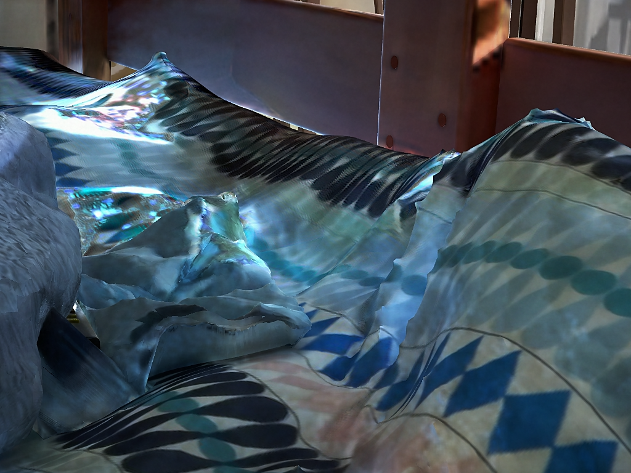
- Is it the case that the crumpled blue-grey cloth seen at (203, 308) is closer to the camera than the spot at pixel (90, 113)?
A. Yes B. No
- A
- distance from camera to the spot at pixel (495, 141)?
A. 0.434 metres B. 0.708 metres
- B
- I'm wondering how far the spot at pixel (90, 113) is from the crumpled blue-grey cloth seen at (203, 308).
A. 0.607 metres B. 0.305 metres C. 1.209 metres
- A
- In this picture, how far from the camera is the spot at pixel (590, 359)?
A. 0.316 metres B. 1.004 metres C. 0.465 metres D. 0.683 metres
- C
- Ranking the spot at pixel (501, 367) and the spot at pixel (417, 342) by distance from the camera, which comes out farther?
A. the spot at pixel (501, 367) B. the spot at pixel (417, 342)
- B
